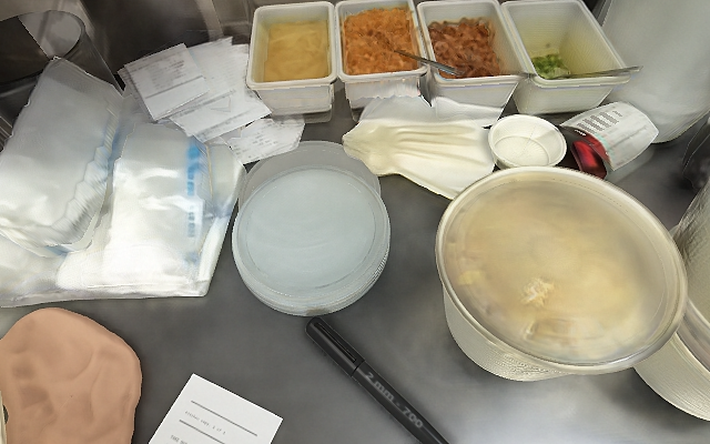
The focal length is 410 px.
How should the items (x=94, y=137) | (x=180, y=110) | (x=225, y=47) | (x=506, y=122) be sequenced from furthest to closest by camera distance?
(x=225, y=47), (x=506, y=122), (x=180, y=110), (x=94, y=137)

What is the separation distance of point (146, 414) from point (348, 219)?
217mm

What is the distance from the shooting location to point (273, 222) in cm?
36.8

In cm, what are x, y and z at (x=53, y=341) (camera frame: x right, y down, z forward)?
(-24.2, 9.6, 33.0)

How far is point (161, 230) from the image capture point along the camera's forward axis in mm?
358

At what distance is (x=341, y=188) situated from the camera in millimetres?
386

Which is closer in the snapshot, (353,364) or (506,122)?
(353,364)

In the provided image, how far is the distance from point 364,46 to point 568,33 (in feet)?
0.782

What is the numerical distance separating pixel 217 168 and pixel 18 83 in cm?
17.9

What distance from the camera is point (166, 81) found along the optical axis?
1.324ft

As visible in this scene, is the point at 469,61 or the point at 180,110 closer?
the point at 180,110

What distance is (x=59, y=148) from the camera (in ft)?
1.161

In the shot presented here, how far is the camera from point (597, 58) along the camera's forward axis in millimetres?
419

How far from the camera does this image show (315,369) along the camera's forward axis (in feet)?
1.045

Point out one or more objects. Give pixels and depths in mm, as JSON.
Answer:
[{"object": "black marker pen", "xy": [392, 403], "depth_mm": 290}, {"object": "orange food", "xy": [379, 28], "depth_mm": 440}]

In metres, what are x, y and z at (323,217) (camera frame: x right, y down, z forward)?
(-0.028, -0.004, 0.369)

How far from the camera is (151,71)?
16.21 inches

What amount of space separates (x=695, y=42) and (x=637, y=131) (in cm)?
7.9
